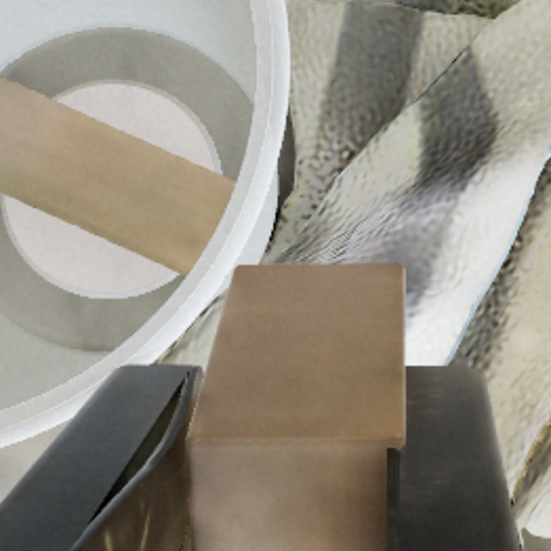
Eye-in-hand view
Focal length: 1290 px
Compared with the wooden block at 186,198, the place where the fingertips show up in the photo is lower.
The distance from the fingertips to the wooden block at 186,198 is 9 in.
